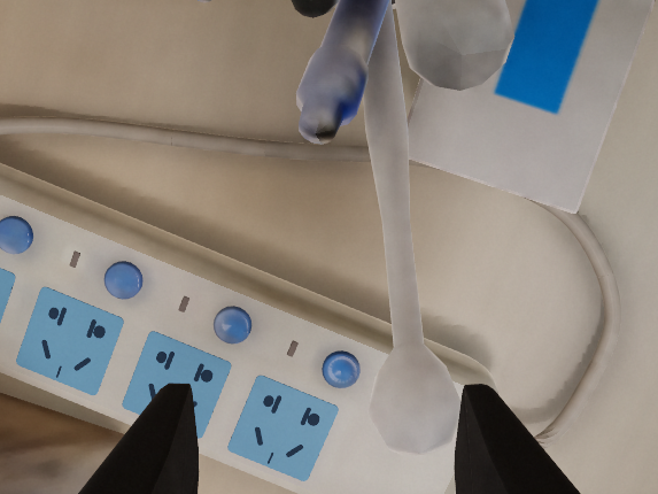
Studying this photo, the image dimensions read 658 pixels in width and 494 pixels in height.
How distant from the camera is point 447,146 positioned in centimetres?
26.0

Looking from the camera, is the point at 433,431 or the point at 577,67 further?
the point at 577,67

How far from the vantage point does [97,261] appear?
0.343m

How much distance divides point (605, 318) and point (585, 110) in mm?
127

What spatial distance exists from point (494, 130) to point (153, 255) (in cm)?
14.0

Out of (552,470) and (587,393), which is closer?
(552,470)

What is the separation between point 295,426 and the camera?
352 mm

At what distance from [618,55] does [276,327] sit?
15.4 cm

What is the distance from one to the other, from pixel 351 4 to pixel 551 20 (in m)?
0.067

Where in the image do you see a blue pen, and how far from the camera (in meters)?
[334,105], 0.192 meters

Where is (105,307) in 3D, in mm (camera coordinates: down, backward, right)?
(22, -346, -81)

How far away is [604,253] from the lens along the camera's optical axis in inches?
13.99

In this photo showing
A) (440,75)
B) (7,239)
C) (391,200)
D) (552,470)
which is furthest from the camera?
(7,239)

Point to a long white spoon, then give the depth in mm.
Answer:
(418, 416), 164 mm

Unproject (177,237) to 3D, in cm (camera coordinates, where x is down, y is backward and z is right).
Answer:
(-0.4, -36.0, -5.7)

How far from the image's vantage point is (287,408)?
0.351 metres

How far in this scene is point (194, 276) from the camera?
0.342 metres

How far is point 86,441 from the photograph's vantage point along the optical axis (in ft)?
1.238

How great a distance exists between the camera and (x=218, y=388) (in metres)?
0.351

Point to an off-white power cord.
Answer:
(41, 122)
